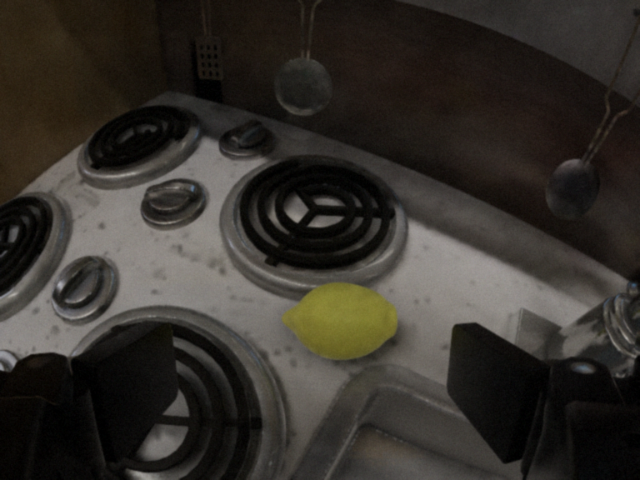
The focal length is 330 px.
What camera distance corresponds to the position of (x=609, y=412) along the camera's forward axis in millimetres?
20

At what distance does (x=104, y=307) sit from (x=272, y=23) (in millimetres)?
264

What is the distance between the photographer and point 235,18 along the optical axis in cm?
26.0

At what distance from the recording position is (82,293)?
0.550 ft

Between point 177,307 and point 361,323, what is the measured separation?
103 millimetres

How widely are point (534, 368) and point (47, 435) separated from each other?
7.2 cm

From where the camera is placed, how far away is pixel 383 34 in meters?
0.215

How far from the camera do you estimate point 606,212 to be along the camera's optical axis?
0.204 meters

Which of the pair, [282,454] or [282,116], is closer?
[282,454]

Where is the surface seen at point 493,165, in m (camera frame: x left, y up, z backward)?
(-0.144, 0.062, -0.242)

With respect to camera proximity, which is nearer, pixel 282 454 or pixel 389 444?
pixel 282 454

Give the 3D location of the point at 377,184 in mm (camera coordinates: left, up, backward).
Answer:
(-45, 43, -250)

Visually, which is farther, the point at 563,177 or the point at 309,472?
the point at 563,177

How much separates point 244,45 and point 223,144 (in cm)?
10.5

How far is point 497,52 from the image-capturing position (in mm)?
181

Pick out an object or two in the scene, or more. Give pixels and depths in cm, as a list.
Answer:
- yellow lemon (321, 329): 14.9 cm
- hanging spatula (204, 40): 22.3 cm
- hob knob (172, 192): 22.2 cm
- hanging utensil (299, 82): 21.7 cm

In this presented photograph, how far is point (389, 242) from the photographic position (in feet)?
0.702

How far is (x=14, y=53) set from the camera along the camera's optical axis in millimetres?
169
